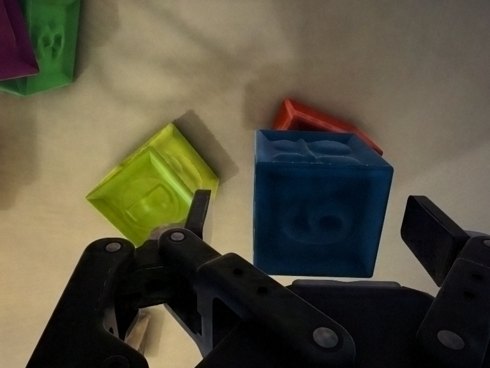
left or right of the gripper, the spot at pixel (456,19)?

Right

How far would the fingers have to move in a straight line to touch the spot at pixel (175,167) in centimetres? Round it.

9 cm

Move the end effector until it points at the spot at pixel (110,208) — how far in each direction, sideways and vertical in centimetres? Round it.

Left: 11 cm; down: 2 cm

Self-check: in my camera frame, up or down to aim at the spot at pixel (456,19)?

Up

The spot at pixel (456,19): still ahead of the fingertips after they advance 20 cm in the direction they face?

No

